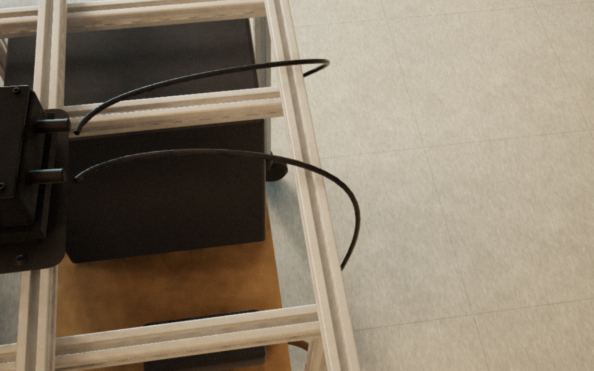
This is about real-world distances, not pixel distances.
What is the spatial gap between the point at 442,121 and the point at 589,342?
436mm

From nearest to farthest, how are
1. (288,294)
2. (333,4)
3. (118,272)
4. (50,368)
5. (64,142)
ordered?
(50,368)
(64,142)
(118,272)
(288,294)
(333,4)

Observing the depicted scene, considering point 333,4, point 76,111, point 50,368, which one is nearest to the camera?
point 50,368

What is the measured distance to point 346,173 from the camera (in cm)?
111.5

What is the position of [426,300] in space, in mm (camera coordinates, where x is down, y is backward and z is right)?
(176, -1005, 198)

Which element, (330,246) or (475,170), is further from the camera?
(475,170)

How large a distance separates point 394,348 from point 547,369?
0.736 feet

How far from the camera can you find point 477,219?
1079mm

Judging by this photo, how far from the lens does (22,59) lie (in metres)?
0.654

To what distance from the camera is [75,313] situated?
801 millimetres

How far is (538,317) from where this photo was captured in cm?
99.8

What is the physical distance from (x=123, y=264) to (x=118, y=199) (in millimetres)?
154

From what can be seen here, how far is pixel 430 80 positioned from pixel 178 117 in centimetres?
76.9

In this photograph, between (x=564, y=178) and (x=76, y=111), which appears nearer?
(x=76, y=111)

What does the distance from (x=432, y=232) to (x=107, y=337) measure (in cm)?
70.6

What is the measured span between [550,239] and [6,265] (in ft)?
2.837

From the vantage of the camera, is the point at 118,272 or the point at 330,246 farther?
the point at 118,272

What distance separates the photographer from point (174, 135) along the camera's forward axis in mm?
624

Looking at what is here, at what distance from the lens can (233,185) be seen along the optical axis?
0.720 m

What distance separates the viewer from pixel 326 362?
0.438 m

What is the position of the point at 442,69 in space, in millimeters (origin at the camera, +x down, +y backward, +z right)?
(-217, -1237, 274)

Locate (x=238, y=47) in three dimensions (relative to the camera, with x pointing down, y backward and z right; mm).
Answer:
(-140, -671, -60)

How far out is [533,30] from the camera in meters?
1.296
